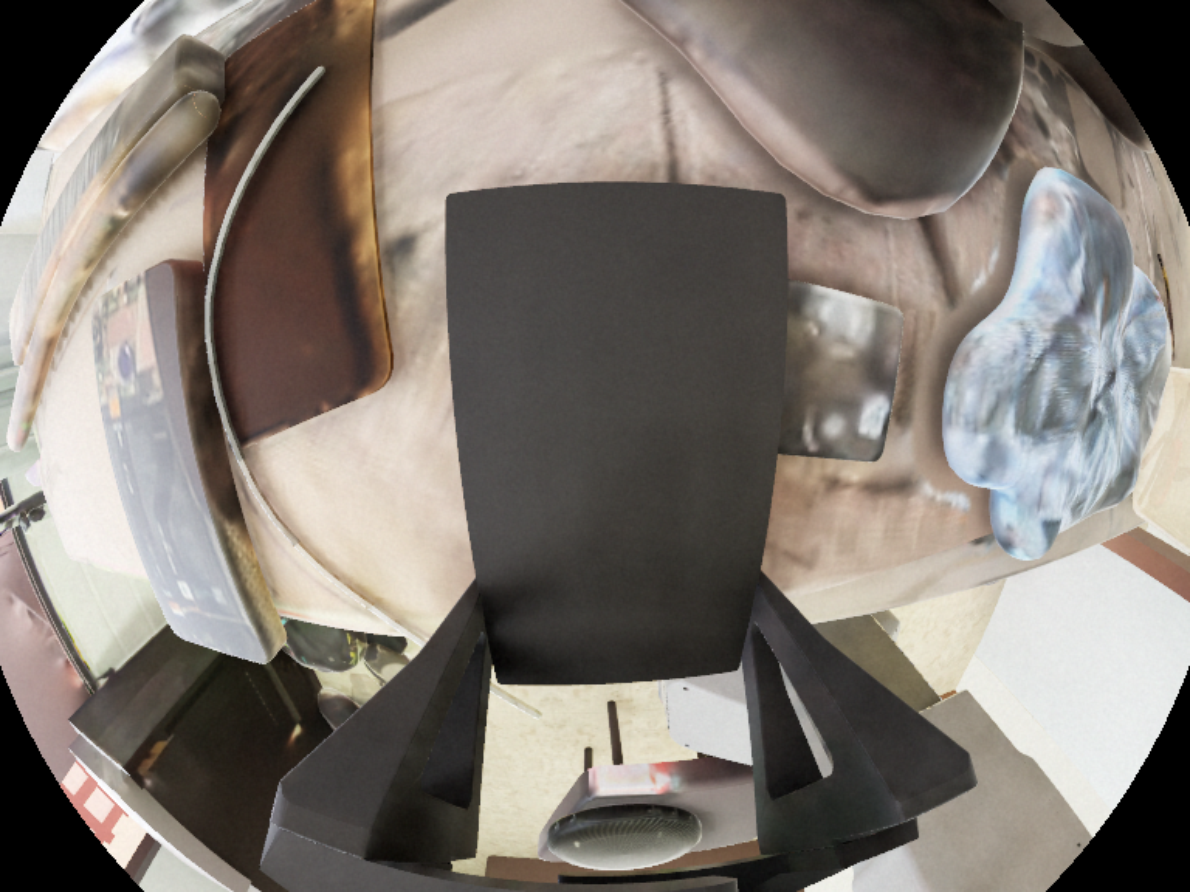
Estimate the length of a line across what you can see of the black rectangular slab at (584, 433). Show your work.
Real size ~ 7.1 cm
Opposite edges: (455, 437), (780, 427)
Size in the image = sqrt((780 - 455)**2 + (437 - 427)**2) = 325 px
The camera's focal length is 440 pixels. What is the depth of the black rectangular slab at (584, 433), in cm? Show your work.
Depth = focal length * real size / size in the image = 440 * 7.1 / 325 = 9.6 cm
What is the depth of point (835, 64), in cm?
6.6
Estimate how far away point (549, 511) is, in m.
0.10
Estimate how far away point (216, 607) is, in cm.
12.0
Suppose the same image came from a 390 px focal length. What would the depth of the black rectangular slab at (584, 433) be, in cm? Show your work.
Depth = focal length * real size / size in the image = 390 * 7.1 / 325 = 8.5 cm
